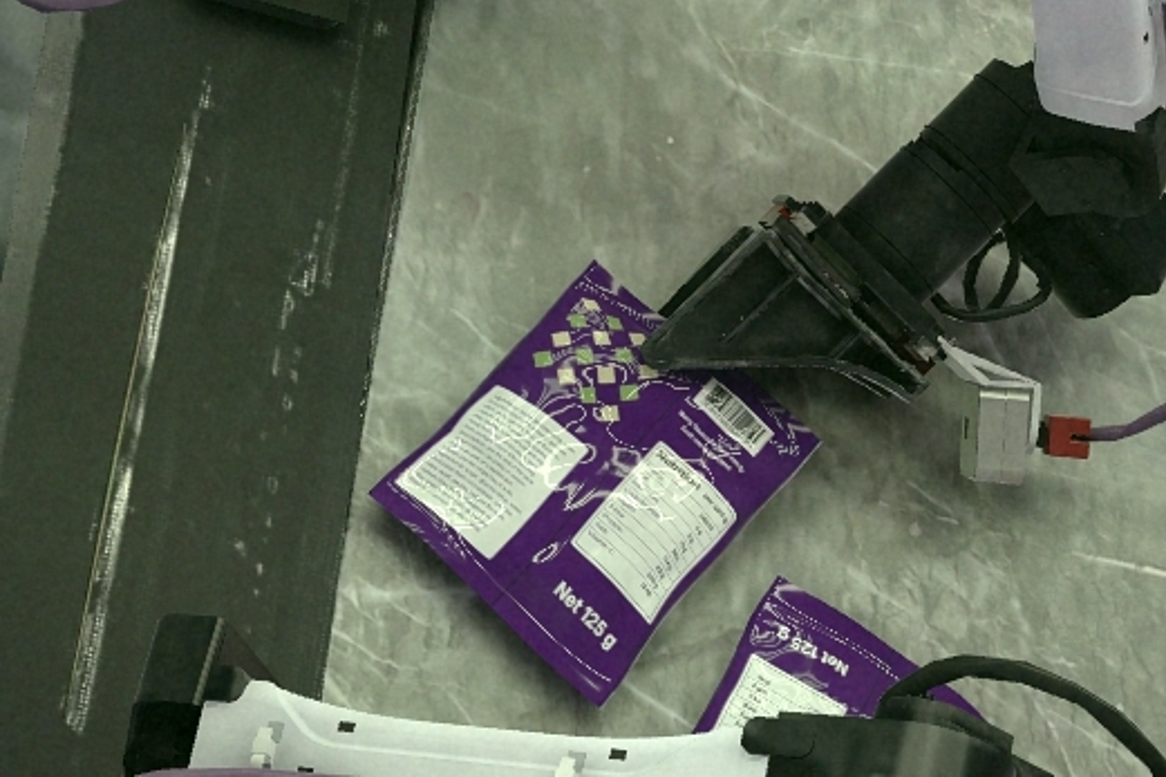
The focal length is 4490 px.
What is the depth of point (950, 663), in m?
1.311
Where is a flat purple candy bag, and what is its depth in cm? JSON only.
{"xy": [556, 516], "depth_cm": 192.5}
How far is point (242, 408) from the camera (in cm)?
192.0
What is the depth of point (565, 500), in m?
1.927
